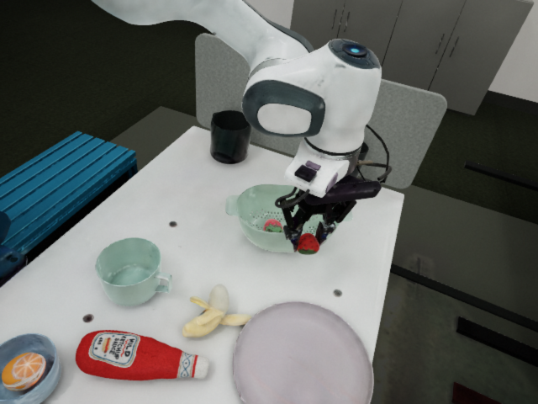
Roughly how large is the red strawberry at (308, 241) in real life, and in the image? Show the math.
Real span: about 4.2 cm
Opposite edges: (308, 233), (308, 255)
Apparent span = 255 - 233 = 22 px
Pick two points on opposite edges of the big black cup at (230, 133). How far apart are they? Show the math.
Real span: about 17.7 cm
Opposite edges: (229, 163), (231, 110)
Apparent span = sqrt((231 - 229)^2 + (163 - 110)^2) = 53 px
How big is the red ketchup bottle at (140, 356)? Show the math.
Real span: about 22.5 cm
Opposite edges: (76, 350), (209, 364)
Apparent span = sqrt((209 - 76)^2 + (364 - 350)^2) = 134 px
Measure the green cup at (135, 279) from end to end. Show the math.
Real span: about 14.2 cm
Opposite edges: (120, 240), (145, 302)
Apparent span = sqrt((145 - 120)^2 + (302 - 240)^2) = 67 px
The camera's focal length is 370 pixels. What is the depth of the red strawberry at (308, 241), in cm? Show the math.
Depth = focal length * real span / apparent span = 370 * 4.2 / 22 = 70.6 cm
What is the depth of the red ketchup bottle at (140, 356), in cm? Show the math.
Depth = focal length * real span / apparent span = 370 * 22.5 / 134 = 62.1 cm
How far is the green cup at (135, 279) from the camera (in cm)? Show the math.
Depth = focal length * real span / apparent span = 370 * 14.2 / 67 = 78.4 cm
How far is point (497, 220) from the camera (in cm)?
204.6
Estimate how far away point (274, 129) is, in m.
0.492
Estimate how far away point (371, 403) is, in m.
1.246
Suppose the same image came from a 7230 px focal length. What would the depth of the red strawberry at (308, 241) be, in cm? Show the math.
Depth = focal length * real span / apparent span = 7230 * 4.2 / 22 = 1380.3 cm
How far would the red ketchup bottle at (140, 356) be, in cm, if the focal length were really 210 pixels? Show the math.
Depth = focal length * real span / apparent span = 210 * 22.5 / 134 = 35.3 cm
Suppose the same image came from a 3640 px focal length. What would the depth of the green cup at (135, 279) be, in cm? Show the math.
Depth = focal length * real span / apparent span = 3640 * 14.2 / 67 = 771.5 cm
